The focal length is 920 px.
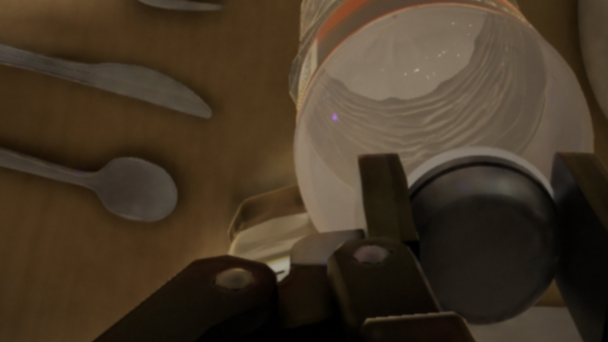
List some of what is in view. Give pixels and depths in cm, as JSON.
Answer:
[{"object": "spoon", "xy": [127, 195], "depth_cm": 46.1}]

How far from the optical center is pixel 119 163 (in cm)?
44.9

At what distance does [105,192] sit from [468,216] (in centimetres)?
32.9

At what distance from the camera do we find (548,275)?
0.156 meters

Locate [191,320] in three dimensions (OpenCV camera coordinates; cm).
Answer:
(-1.3, 1.8, 10.9)

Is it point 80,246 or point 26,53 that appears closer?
point 26,53

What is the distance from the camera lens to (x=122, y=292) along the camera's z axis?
485 millimetres

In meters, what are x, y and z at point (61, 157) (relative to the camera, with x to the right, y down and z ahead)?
(-0.121, -0.007, 0.456)

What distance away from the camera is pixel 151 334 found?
10.6 cm

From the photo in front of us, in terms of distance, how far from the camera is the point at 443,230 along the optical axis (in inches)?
6.07

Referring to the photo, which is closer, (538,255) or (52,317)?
(538,255)

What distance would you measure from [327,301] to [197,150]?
33.4 cm

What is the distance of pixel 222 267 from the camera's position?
0.121 metres

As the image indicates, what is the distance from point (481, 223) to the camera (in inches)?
6.04

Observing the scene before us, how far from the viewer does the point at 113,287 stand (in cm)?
48.4

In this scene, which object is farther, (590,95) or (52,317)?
(52,317)

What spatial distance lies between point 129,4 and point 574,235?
1.025ft
